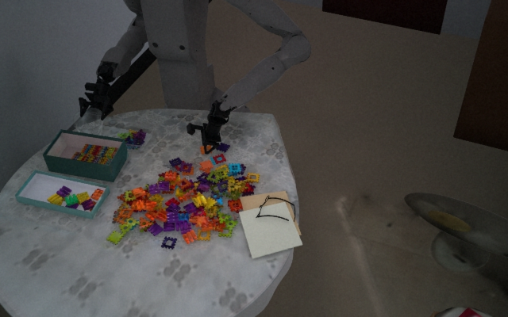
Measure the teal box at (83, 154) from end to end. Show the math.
Real size ≈ 31.8 cm
Endpoints: (46, 148), (125, 161)
Apparent size = √((125 − 46)² + (161 − 148)²) = 80 px
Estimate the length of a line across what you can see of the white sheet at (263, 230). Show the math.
Real size ≈ 18.6 cm
Endpoints: (245, 235), (293, 222)
Apparent size = √((293 − 245)² + (235 − 222)²) = 50 px
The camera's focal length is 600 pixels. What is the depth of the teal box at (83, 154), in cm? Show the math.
Depth = focal length × real size / apparent size = 600 × 31.8 / 80 = 238.5 cm
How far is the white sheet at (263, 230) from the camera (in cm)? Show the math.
Depth = focal length × real size / apparent size = 600 × 18.6 / 50 = 223.2 cm
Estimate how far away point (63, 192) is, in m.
2.329
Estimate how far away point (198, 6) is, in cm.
258.1
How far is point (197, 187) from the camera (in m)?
2.332
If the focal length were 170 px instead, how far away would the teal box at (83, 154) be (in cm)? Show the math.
Depth = focal length × real size / apparent size = 170 × 31.8 / 80 = 67.6 cm
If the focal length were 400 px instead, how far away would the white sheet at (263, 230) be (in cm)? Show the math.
Depth = focal length × real size / apparent size = 400 × 18.6 / 50 = 148.8 cm
